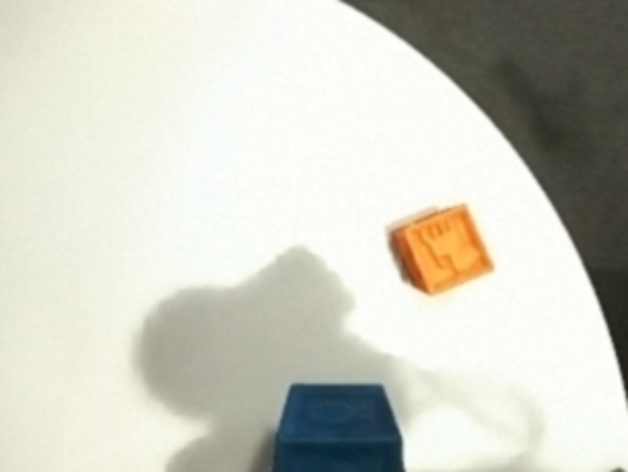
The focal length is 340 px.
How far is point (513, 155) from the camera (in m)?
0.314
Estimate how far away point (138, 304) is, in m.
0.296
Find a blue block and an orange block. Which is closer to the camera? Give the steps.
Blue block: pixel (363, 454), depth: about 14.5 cm
Orange block: pixel (443, 266), depth: about 25.1 cm
Comparison: 14.5 < 25.1
Closer to the camera: blue block
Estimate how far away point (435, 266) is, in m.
0.253
